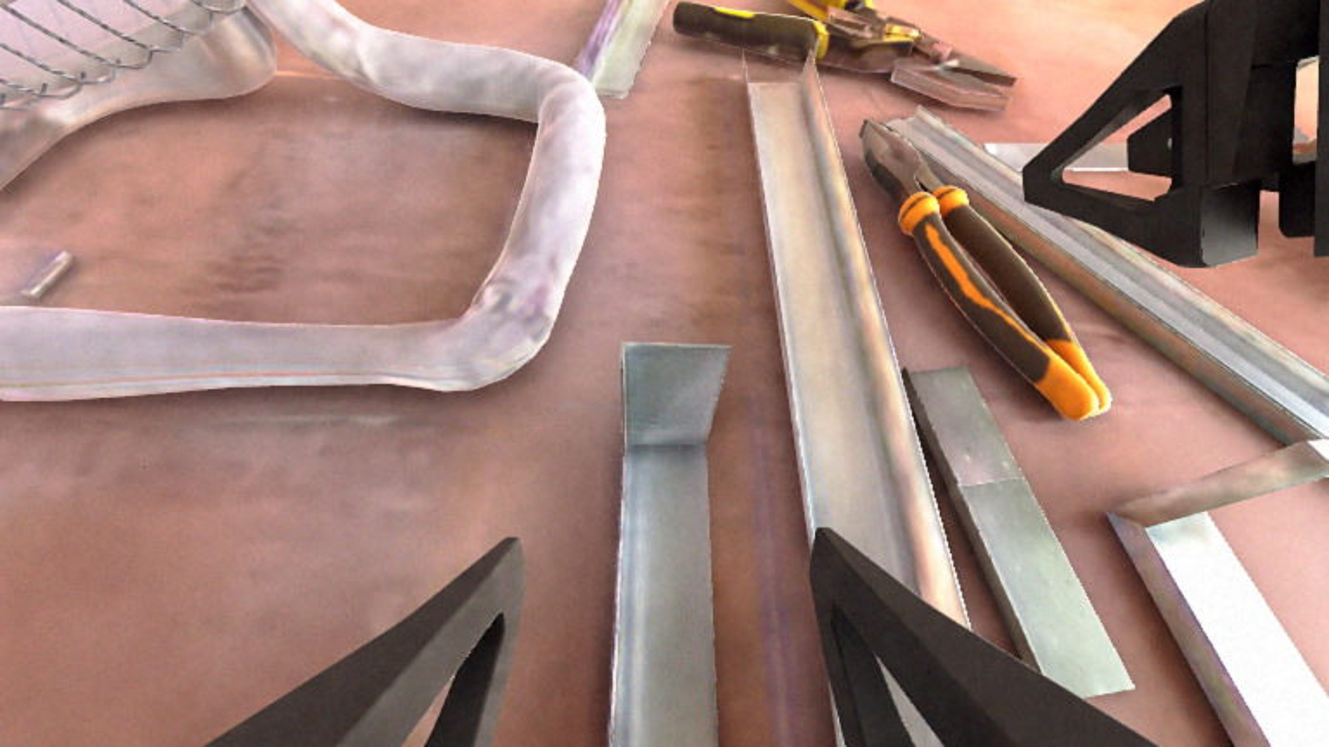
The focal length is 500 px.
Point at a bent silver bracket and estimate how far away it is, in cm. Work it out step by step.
Pixel: (653, 450)
Edges: (617, 543), (709, 547)
Size in pixels = √((709 - 617)² + (547 - 543)²) = 92 px
Real size ≈ 3.6 cm
Depth = focal length · real size / size in pixels = 500 · 3.6 / 92 = 19.6 cm
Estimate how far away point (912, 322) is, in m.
0.255
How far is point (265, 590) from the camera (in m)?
0.190
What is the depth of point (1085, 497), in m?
0.209
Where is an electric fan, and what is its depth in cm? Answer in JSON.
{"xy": [97, 70], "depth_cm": 16.8}
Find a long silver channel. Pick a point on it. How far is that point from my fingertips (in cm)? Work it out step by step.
Where the fingertips would meet: pixel (666, 553), depth ≈ 11.0 cm
Long silver channel: pixel (826, 282), depth ≈ 26.6 cm
Forward = object depth - fingertip depth = 26.6 - 11.0 = 15.6 cm
Right of the fingertips ≈ 8.5 cm
Down from the fingertips ≈ -8.8 cm
Distance = √(forward² + right² + down²) = √(15.6² + 8.5² + (-8.8)²) = 19.8 cm
